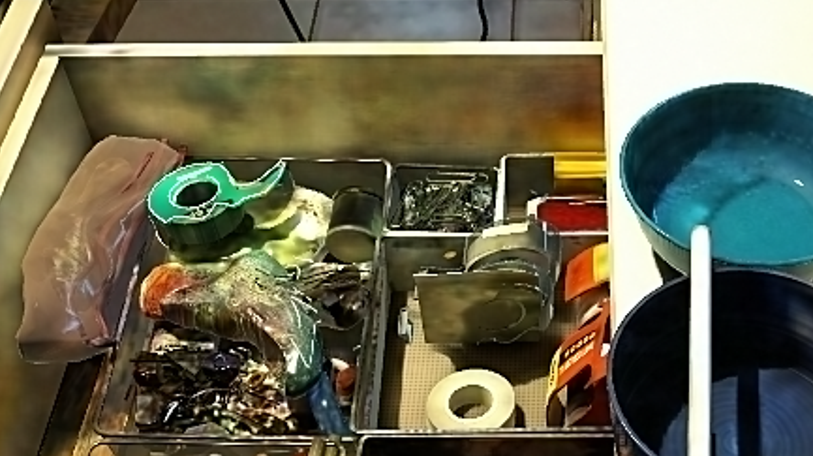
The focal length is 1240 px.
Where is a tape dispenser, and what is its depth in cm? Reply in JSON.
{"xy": [209, 201], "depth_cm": 77.5}
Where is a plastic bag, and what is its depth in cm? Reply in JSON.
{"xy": [100, 197], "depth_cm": 77.6}
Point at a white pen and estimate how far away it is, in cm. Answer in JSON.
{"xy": [701, 312], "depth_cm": 47.2}
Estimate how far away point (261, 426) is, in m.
0.729
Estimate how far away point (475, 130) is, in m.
0.826
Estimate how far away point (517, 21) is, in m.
2.211
